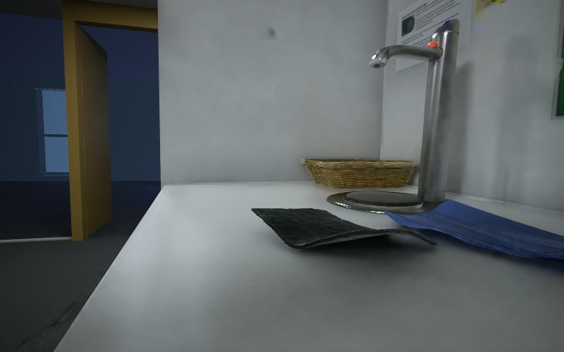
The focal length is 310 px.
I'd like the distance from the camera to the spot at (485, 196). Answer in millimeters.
566
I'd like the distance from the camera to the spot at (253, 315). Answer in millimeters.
166
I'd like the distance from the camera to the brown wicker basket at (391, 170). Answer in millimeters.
702
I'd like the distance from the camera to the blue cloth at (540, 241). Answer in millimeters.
292
